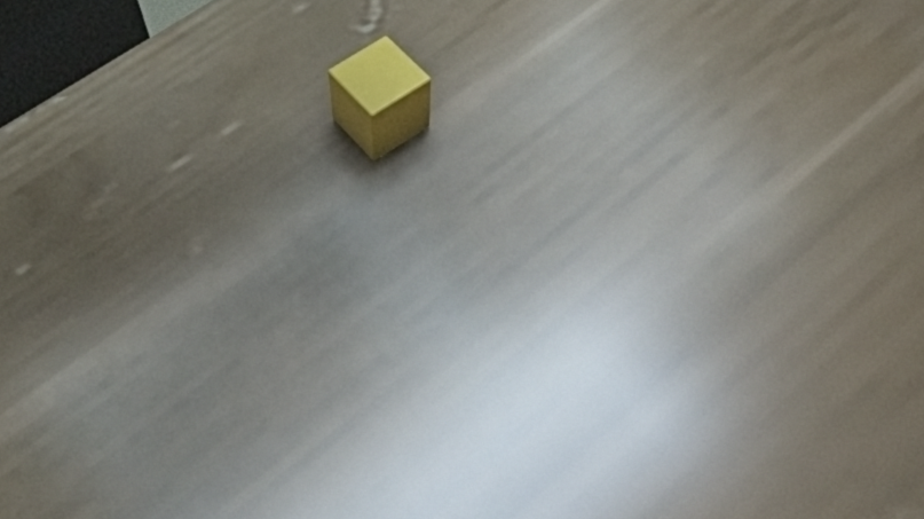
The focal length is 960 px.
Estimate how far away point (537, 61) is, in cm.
38.1
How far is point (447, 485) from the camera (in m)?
0.30
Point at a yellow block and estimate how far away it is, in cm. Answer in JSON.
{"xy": [380, 111], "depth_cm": 33.9}
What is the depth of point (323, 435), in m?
0.31
